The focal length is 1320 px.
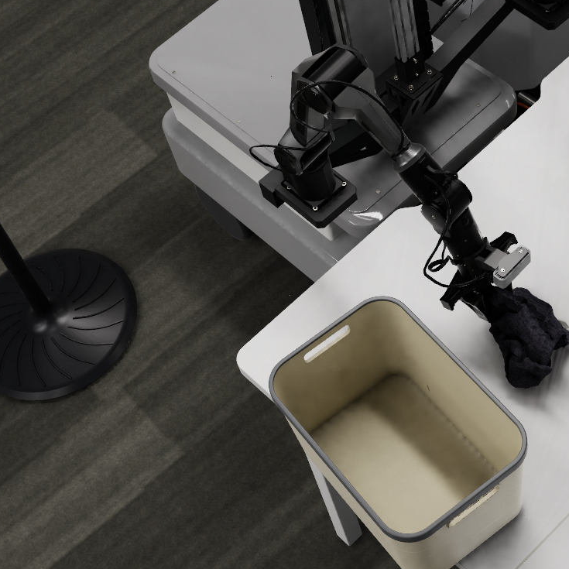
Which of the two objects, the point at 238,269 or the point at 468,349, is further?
the point at 238,269

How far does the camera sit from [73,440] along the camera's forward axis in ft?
10.145

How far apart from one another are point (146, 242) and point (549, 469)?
1.588 meters

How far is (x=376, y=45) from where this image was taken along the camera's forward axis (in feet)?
8.177

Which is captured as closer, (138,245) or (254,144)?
(254,144)

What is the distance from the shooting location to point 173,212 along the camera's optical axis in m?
3.410

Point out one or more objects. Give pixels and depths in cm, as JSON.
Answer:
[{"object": "fan", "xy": [77, 300], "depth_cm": 326.1}, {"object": "dark gray towel", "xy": [529, 319], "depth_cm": 206.6}, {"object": "beige box", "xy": [400, 479], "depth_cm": 206.8}]

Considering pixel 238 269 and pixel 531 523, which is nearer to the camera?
pixel 531 523

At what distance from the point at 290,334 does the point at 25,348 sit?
115.6cm

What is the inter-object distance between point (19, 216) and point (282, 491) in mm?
1109

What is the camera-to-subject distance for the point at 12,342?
323.3cm

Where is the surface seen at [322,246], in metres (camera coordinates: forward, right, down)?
(2.795, 0.080, -0.080)

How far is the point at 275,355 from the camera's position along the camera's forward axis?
2238mm

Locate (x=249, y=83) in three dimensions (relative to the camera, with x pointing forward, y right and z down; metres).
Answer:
(2.812, -0.074, -0.430)

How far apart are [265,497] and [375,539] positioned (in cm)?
26.9

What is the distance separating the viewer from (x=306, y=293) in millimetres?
2296

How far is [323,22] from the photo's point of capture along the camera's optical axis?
236.3 centimetres

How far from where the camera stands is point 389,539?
1845mm
